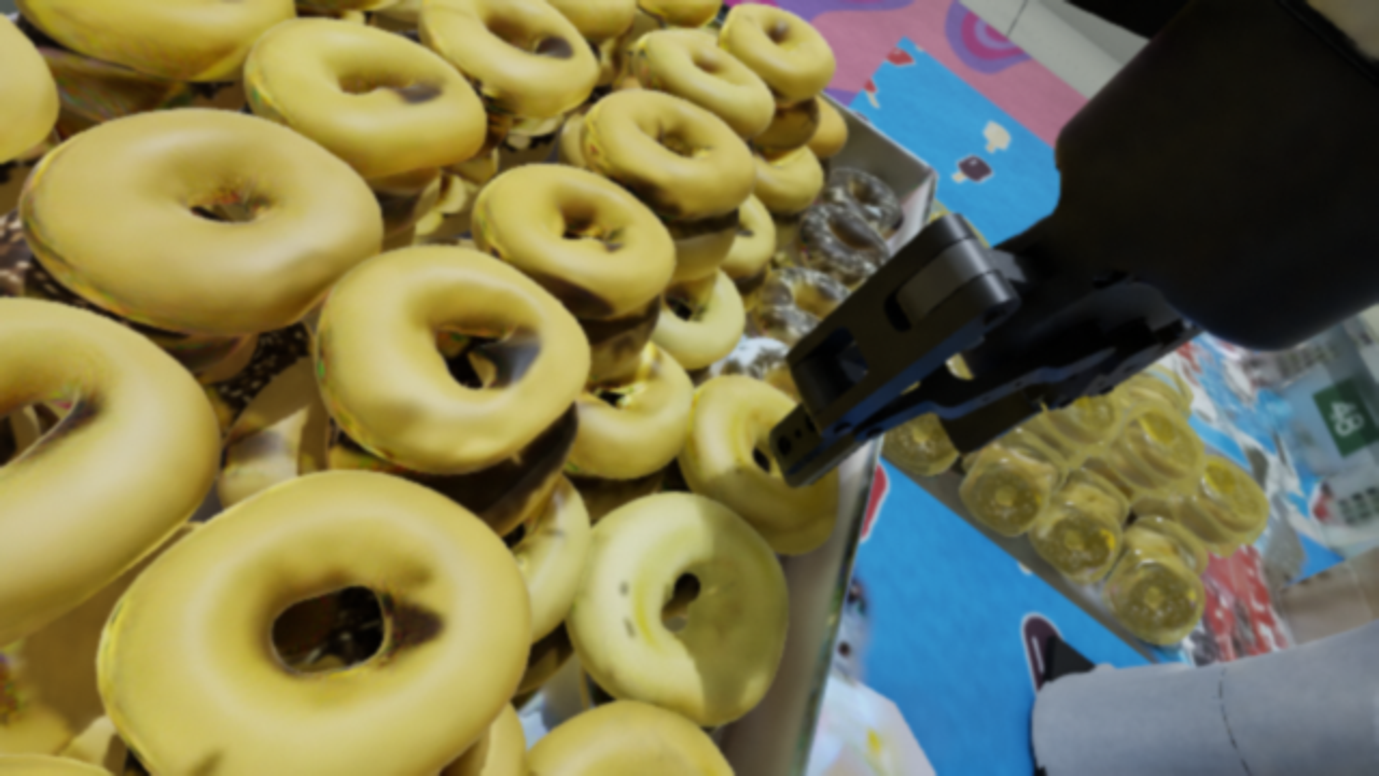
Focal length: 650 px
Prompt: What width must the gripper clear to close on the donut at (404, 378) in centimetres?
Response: 7.0 cm

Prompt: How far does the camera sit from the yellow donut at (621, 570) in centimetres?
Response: 22.1 cm

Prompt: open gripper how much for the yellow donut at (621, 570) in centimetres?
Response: 7.7 cm

